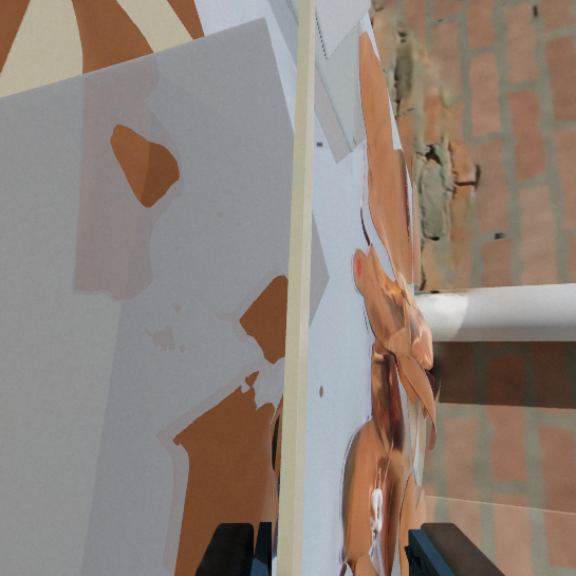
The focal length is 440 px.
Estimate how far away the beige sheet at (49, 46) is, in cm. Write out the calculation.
Actual span ≈ 1.7 cm
Edge pixels: (17, 33), (82, 59)
Span in the image = √((82 - 17)² + (59 - 33)²) = 70 px
Depth = focal length · actual span / span in the image = 440 · 1.7 / 70 = 10.7 cm
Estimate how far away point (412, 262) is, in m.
0.755
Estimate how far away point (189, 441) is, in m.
0.143
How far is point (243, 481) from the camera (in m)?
0.163
